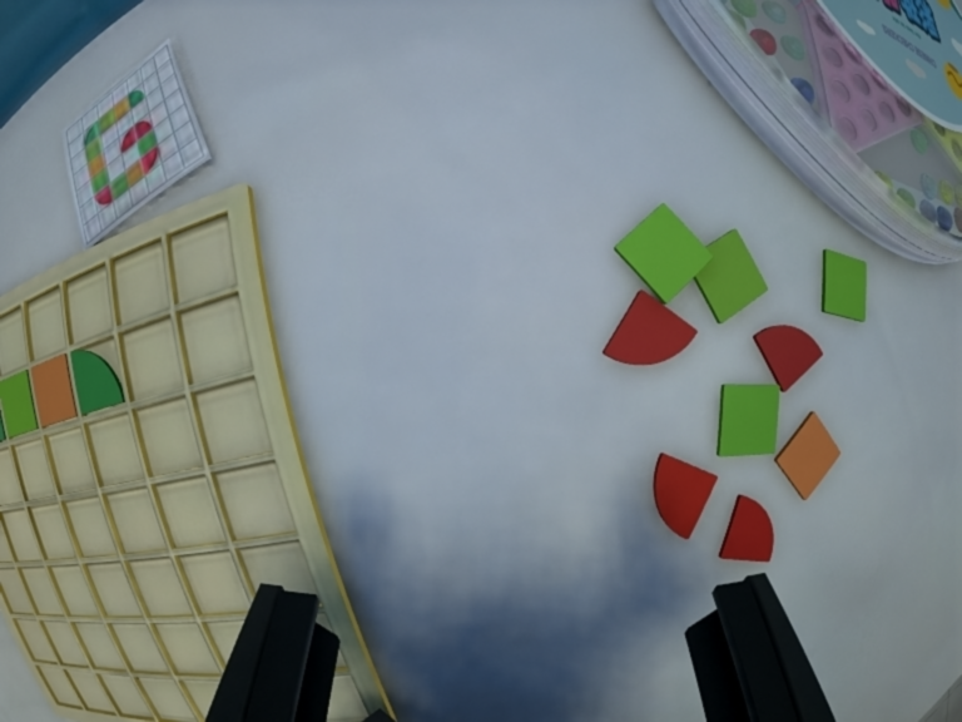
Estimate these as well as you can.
Tell me how far the end effector's fingertips are from the spot at pixel <45, 527>. Report lengths in millimeters.
215 mm
State the lateral offset of the spot at pixel <732, 421> with respect to the gripper tips. Report lengths in millimeters.
83 mm to the right
Is the gripper more to the left than the spot at pixel <72, 458> is? (yes/no)
No
Give the along-axis distance from the fingertip plane to the spot at pixel <732, 421>. Report lengths in millimeters.
62 mm
With 20 mm more along my pointing direction, would I still be short of the spot at pixel <72, 458>? (yes/no)
Yes
